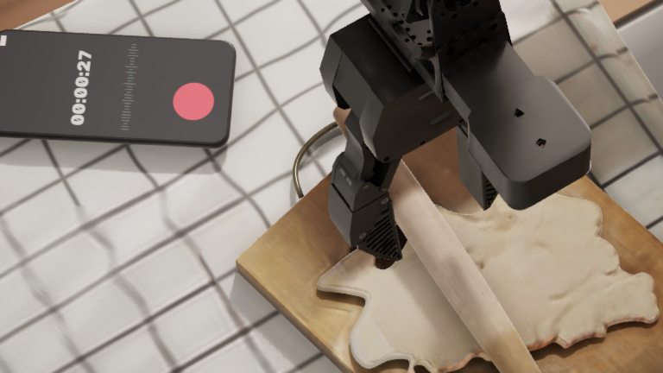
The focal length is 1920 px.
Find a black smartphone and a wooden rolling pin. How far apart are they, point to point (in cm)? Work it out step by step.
Black smartphone: at (78, 98), depth: about 124.2 cm
Wooden rolling pin: at (509, 347), depth: about 114.7 cm
Difference in the image plane: about 31.1 cm
Depth difference = 124.2 - 114.7 = 9.5 cm
Straight-line distance = sqrt(difference in the image plane^2 + depth difference^2) = sqrt(31.1^2 + 9.5^2) = 32.5 cm
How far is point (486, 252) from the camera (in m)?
1.194
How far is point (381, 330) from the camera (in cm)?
117.6
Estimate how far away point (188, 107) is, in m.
1.239
